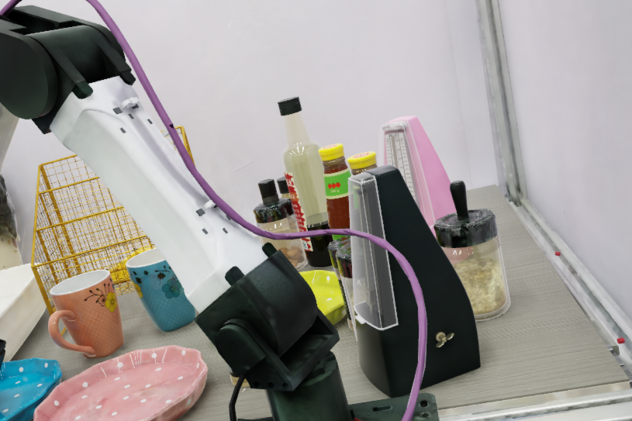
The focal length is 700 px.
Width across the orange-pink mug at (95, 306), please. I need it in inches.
3.9in
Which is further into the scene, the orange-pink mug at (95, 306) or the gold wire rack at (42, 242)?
the gold wire rack
